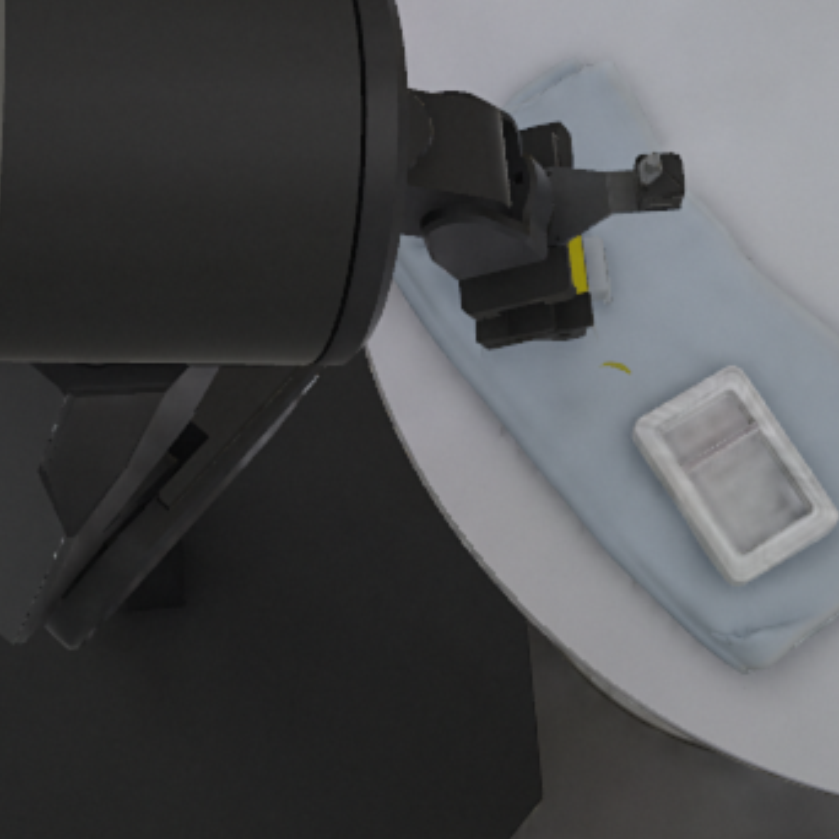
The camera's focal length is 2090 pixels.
[INFO] required jaw opening for the white rectangular container at (x=759, y=482) (m): 0.08
[INFO] the white rectangular container at (x=759, y=482) length estimate (m): 0.11
[INFO] depth at the white rectangular container at (x=759, y=482) (m): 1.23
